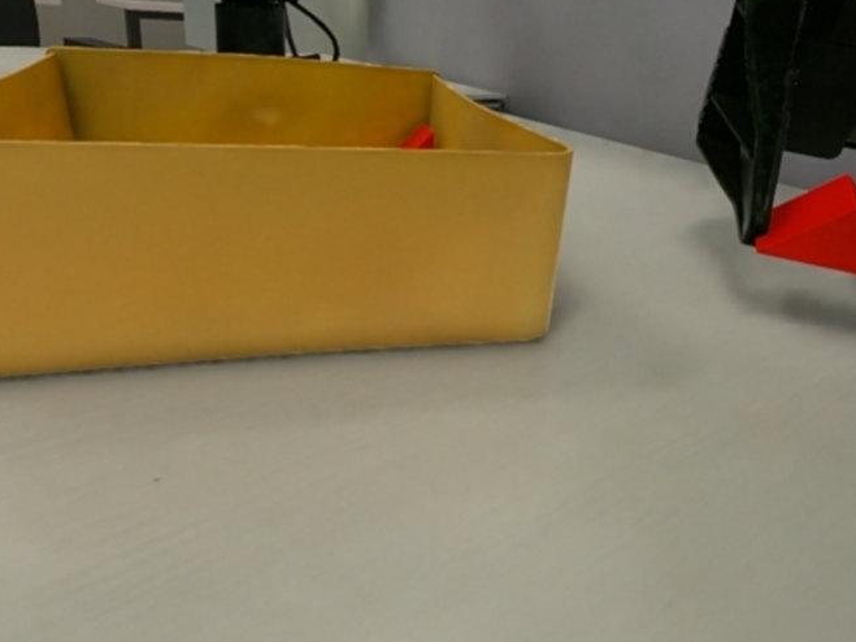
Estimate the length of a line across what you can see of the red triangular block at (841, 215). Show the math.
Actual span: about 3.3 cm
Edges: (830, 268), (850, 175)
Span in the image = sqrt((850 - 830)^2 + (268 - 175)^2) = 95 px
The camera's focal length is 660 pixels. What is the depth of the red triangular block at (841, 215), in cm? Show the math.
Distance from the camera = focal length * actual span / span in the image = 660 * 3.3 / 95 = 22.9 cm
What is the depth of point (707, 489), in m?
0.15
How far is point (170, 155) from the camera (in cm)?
16.0
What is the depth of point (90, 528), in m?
0.13
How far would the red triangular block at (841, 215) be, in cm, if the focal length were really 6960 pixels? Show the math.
Distance from the camera = focal length * actual span / span in the image = 6960 * 3.3 / 95 = 241.8 cm
